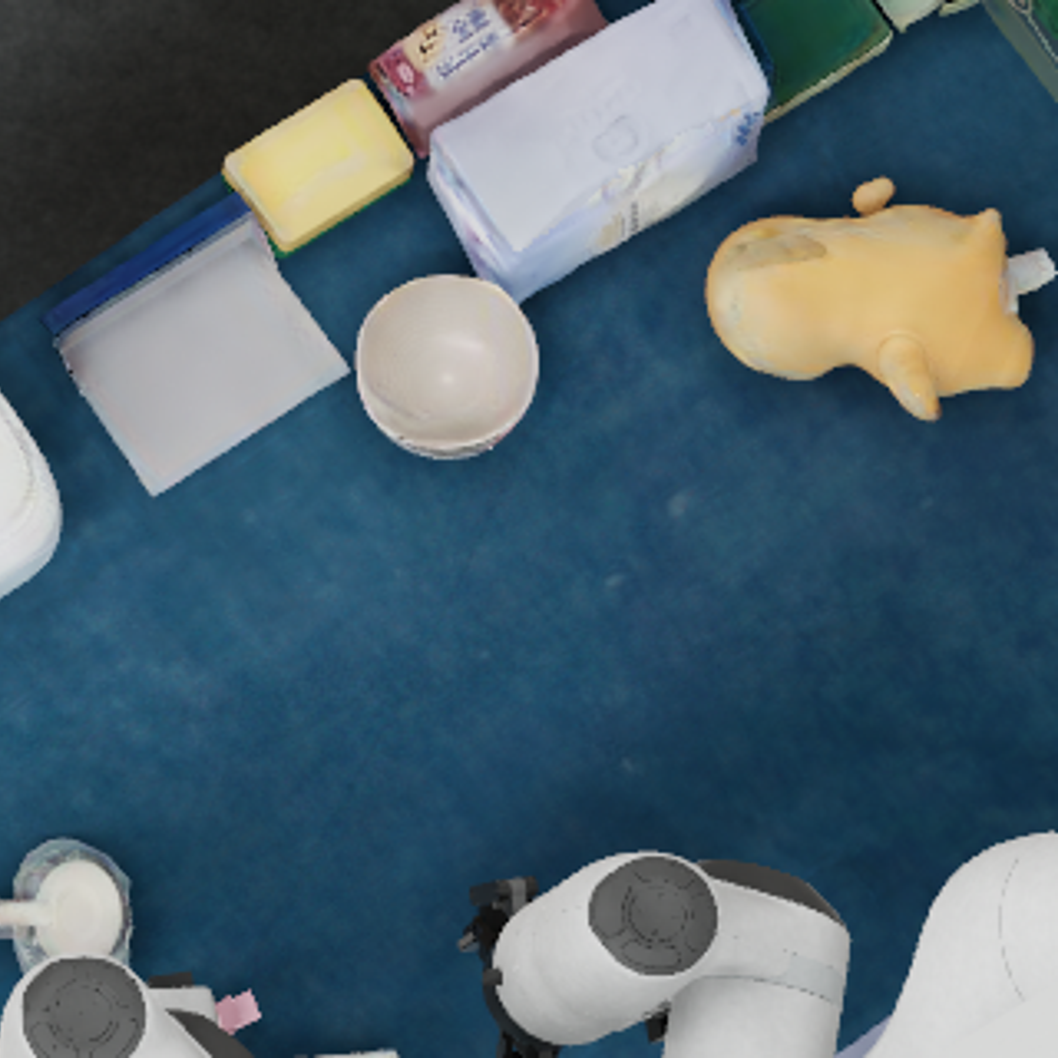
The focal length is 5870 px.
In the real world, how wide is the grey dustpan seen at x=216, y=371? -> 0.15 m
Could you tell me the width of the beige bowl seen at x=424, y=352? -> 0.12 m
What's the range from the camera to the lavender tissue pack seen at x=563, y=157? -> 3.78 m
